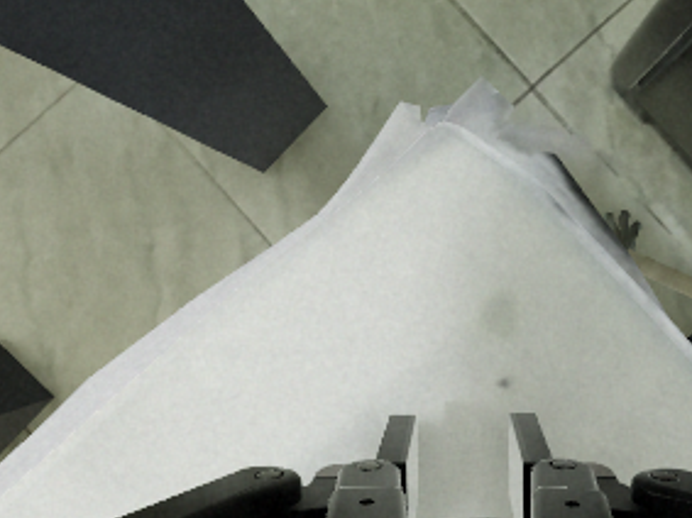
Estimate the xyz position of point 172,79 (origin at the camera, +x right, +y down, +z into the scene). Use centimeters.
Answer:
(-14.3, -15.3, 65.4)

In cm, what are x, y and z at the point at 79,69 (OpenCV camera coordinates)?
(-18.1, -13.2, 54.4)

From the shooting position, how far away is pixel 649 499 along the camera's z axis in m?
0.125

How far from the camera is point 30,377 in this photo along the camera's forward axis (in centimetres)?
110.6

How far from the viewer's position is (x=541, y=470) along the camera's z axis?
0.135 metres

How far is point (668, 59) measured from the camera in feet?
2.595

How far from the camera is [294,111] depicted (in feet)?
3.144

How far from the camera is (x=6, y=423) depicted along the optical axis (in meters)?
1.033

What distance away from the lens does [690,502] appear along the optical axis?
4.68 inches

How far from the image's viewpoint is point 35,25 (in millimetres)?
475

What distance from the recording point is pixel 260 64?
76.7 centimetres
